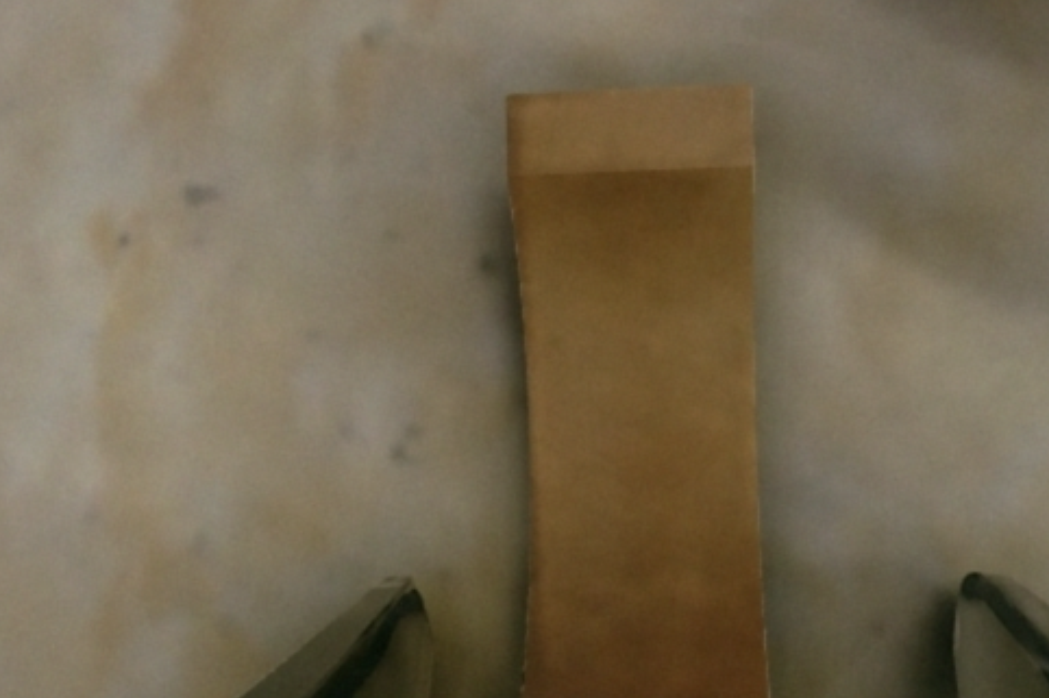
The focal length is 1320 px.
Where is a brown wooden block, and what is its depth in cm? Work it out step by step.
Pixel: (634, 633)
Edges: (531, 473), (757, 465)
Span in pixels = √((757 - 531)² + (473 - 465)²) = 226 px
Actual span ≈ 2.5 cm
Depth = focal length × actual span / span in pixels = 1320 × 2.5 / 226 = 14.6 cm
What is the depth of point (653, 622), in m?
0.142
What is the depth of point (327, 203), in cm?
16.4
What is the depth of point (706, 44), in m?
0.163
